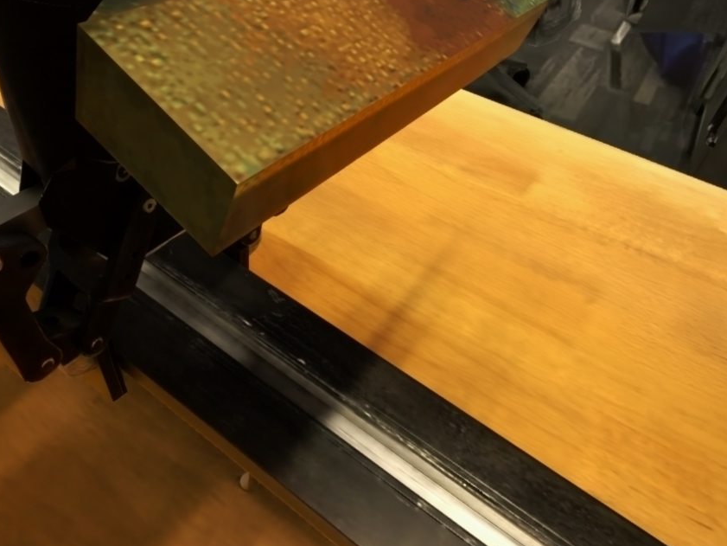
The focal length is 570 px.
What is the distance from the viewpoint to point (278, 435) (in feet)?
0.675

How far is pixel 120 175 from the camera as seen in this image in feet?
0.591

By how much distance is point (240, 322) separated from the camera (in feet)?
0.783

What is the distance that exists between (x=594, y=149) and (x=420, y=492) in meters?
0.421

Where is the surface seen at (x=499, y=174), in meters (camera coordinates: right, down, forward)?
(0.113, -0.082, 0.477)

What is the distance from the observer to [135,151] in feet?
0.305

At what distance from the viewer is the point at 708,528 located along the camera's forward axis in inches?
10.77

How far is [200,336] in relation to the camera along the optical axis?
232 mm

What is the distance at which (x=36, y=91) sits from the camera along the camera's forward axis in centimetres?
14.6

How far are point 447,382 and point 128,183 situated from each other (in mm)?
200

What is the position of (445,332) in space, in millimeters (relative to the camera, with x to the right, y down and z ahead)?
(49, 36, 341)

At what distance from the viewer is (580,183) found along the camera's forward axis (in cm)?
48.2

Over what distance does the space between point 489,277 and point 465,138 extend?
0.180 m

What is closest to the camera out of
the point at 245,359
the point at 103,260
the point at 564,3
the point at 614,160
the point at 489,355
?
the point at 103,260

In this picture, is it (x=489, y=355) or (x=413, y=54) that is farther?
(x=489, y=355)

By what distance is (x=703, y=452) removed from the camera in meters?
0.304

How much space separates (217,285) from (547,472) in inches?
6.09

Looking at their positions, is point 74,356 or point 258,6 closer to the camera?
point 258,6

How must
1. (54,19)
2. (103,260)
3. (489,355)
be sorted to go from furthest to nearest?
(489,355) > (103,260) > (54,19)

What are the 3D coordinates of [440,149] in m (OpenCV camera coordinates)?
(0.066, -0.106, 0.493)

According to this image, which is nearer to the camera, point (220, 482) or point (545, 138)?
point (220, 482)

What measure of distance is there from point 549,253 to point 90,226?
0.318 metres

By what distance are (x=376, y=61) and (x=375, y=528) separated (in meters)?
0.147
